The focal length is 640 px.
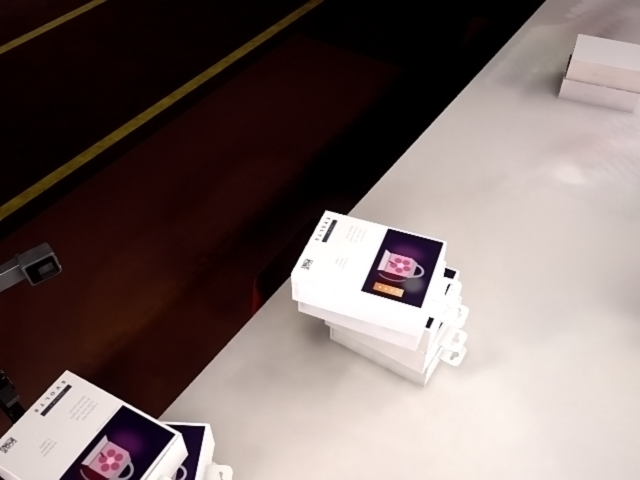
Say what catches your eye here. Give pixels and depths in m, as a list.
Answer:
- box [593, 62]: 1.372 m

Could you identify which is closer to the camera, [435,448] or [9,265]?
[9,265]

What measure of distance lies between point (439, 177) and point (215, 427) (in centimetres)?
65.9

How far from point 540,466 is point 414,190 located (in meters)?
0.566

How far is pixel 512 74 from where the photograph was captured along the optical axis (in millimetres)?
1524

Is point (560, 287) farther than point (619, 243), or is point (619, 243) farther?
point (619, 243)

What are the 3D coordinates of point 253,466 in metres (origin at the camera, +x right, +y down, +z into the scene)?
(-0.089, 0.302, 0.848)

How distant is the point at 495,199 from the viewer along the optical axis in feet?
3.984

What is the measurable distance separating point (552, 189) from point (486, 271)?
269 millimetres

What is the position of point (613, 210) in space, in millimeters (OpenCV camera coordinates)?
(550, -55, 1192)

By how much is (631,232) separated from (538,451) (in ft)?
1.626

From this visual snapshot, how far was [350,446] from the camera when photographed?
86.7 centimetres

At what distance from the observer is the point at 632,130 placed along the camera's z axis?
1.366 metres

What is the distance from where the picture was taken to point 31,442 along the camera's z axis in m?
0.660

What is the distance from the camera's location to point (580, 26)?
1688mm

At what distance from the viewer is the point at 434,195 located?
122.3 centimetres

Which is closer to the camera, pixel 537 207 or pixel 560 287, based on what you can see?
pixel 560 287

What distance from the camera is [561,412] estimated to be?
901mm
